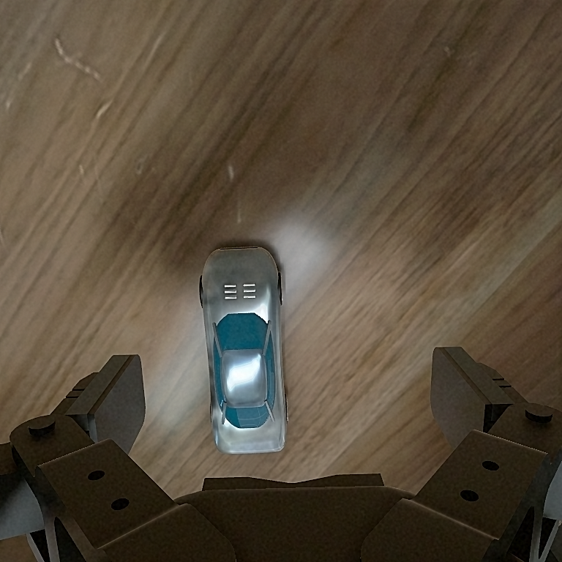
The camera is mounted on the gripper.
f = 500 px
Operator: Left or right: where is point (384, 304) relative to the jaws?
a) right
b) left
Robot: a
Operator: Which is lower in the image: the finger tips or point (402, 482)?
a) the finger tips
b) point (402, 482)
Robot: b
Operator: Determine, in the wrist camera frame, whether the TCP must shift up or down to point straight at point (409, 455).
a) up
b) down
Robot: b
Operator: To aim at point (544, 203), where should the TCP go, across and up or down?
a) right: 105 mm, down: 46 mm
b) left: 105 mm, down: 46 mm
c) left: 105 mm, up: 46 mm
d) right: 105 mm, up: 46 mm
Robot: d
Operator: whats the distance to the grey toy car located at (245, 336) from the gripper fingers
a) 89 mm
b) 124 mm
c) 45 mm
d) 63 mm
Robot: c
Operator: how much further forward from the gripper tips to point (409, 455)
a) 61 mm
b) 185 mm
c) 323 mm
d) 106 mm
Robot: a
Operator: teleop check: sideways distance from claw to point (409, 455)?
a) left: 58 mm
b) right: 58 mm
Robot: b
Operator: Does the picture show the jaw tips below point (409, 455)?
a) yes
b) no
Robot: b
